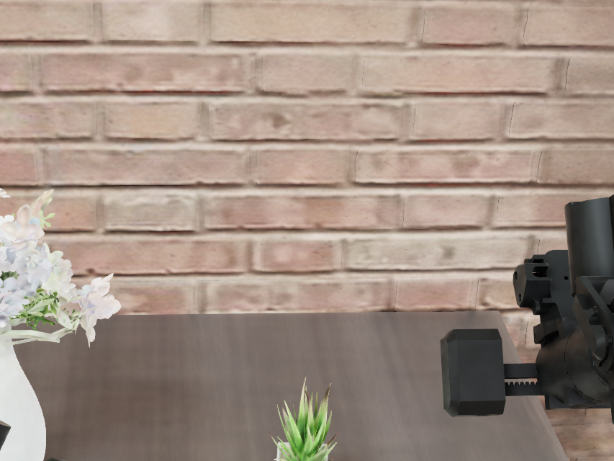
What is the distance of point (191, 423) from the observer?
1.37 m

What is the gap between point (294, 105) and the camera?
1462 millimetres

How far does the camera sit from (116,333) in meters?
1.52

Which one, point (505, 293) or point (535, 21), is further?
point (505, 293)

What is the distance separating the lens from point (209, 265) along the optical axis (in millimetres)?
1543

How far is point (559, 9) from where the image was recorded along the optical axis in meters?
1.45

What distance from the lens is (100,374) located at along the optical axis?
56.78 inches

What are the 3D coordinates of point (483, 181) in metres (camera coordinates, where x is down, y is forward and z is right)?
(-0.062, 1.537, 0.225)

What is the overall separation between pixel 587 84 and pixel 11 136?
70.4cm

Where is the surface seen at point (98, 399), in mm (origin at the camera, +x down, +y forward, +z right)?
(196, 1399, -242)

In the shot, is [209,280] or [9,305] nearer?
[9,305]

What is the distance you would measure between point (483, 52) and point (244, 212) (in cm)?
35.4

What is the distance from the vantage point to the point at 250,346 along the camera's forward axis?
1.51m

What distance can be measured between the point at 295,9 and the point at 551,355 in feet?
2.26

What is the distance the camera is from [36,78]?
4.633 feet

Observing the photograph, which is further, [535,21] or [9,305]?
[535,21]

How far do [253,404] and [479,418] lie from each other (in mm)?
263
